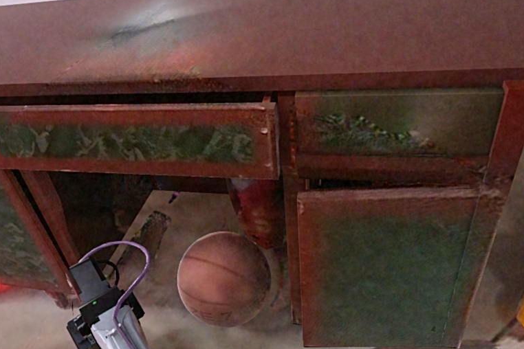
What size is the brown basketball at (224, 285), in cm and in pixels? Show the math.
True span ≈ 22.3 cm
Opposite edges: (224, 231), (224, 327)
Span in the image = 327 − 231 = 96 px
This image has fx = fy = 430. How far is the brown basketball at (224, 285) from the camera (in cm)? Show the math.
Distance from the camera = focal length × true span ÷ span in the image = 430 × 22.3 ÷ 96 = 99.9 cm
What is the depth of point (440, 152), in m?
0.56
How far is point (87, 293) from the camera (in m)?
0.71
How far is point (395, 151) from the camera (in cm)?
57.4
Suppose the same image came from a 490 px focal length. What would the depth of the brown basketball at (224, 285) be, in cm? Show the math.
Distance from the camera = focal length × true span ÷ span in the image = 490 × 22.3 ÷ 96 = 113.8 cm
